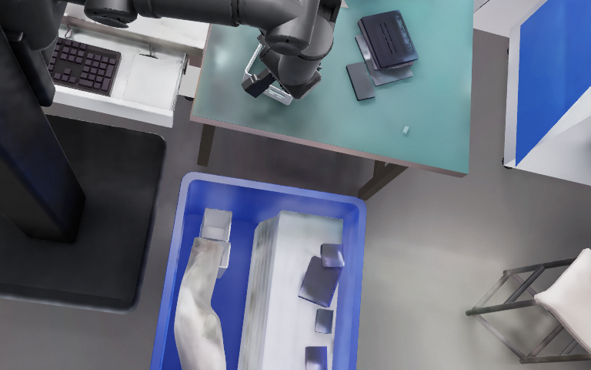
**What's the distance from my viewpoint to the dark rectangular block @ (312, 290)?**
1.58 metres

**Less than 2.4 metres from the camera: is that where point (155, 107) is? Return a boolean.**
true

**Distance of the grey tray @ (402, 73) from the lens?**
1.65 metres

